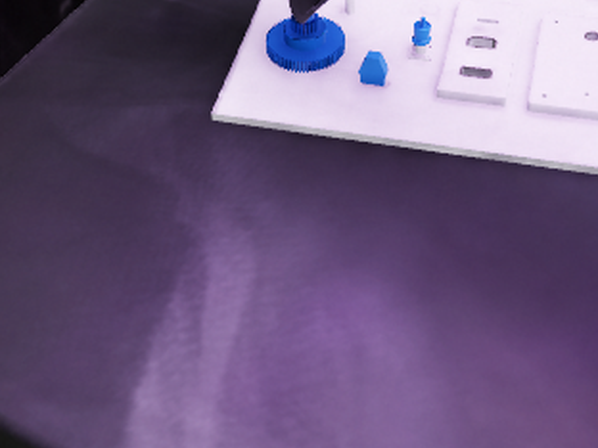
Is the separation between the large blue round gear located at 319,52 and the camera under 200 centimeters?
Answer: Yes
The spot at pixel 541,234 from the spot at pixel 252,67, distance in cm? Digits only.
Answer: 26.3
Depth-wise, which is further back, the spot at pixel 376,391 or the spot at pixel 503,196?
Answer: spot at pixel 503,196
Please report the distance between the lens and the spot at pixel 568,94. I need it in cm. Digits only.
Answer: 86.8
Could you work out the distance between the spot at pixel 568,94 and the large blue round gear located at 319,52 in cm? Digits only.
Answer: 18.8
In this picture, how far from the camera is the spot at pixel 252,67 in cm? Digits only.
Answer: 91.3
